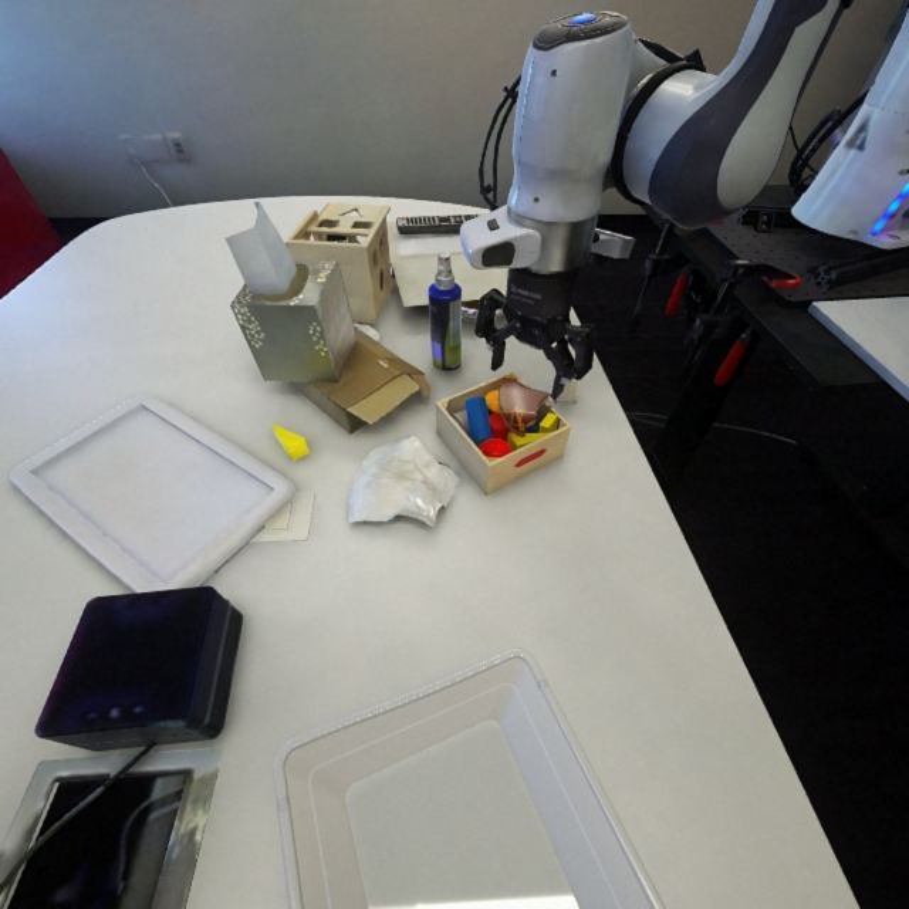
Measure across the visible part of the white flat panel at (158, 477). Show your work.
Real span ≈ 20.8 cm
Opposite edges: (89, 553), (205, 427)
Span in pixels = √((205 − 89)² + (553 − 427)²) = 171 px
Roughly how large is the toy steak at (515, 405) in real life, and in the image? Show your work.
Real span ≈ 5.7 cm
Opposite edges: (498, 397), (536, 416)
Span in pixels = √((536 − 498)² + (416 − 397)²) = 42 px
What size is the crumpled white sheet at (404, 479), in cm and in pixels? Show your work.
Real span ≈ 13.8 cm
Opposite edges: (355, 477), (458, 483)
Span in pixels = √((458 − 355)² + (483 − 477)²) = 103 px
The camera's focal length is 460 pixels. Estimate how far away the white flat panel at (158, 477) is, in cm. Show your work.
Distance from the camera = focal length × real span ÷ span in pixels = 460 × 20.8 ÷ 171 = 56.0 cm
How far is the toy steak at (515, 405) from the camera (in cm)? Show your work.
Distance from the camera = focal length × real span ÷ span in pixels = 460 × 5.7 ÷ 42 = 62.4 cm
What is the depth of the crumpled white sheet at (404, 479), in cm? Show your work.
Distance from the camera = focal length × real span ÷ span in pixels = 460 × 13.8 ÷ 103 = 61.6 cm
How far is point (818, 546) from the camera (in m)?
1.421
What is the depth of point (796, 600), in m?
1.305
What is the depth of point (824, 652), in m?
1.210
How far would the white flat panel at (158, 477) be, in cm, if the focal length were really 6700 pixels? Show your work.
Distance from the camera = focal length × real span ÷ span in pixels = 6700 × 20.8 ÷ 171 = 815.0 cm
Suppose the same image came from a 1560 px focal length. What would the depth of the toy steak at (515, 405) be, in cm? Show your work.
Distance from the camera = focal length × real span ÷ span in pixels = 1560 × 5.7 ÷ 42 = 211.7 cm
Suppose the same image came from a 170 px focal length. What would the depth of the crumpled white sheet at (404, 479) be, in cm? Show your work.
Distance from the camera = focal length × real span ÷ span in pixels = 170 × 13.8 ÷ 103 = 22.8 cm
